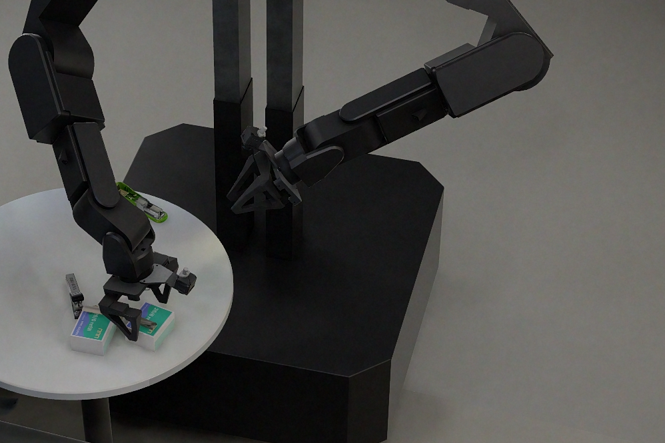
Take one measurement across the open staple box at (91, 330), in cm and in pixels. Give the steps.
Real size ~ 6.2 cm
Endpoints: (75, 323), (111, 339)
Apparent size = sqrt((111 - 75)**2 + (339 - 323)**2) = 39 px
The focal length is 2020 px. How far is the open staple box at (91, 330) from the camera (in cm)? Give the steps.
Distance = focal length * real size / apparent size = 2020 * 6.2 / 39 = 321.1 cm
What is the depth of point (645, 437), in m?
3.728
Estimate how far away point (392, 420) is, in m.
3.704
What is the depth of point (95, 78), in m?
4.575
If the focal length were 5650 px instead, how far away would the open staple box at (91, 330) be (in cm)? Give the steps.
Distance = focal length * real size / apparent size = 5650 * 6.2 / 39 = 898.2 cm
